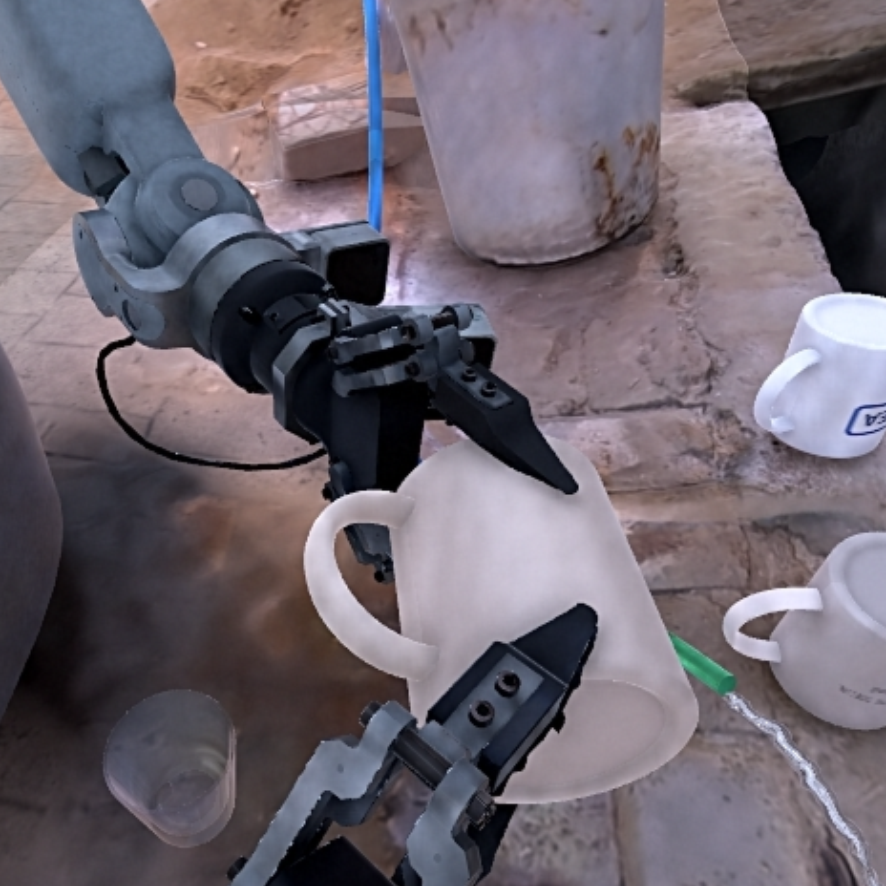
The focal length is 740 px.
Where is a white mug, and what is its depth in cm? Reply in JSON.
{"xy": [825, 652], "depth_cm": 43.1}
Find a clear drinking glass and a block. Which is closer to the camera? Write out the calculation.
Clear drinking glass: pixel (193, 734), depth ≈ 47.8 cm
Block: pixel (335, 149), depth ≈ 113.6 cm
Compare the depths: 47.8 < 113.6
Answer: clear drinking glass
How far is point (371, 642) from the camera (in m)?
0.21
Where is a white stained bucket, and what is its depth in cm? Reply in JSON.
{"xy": [533, 151], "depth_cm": 81.6}
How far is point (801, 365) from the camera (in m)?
0.54
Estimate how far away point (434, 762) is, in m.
0.14
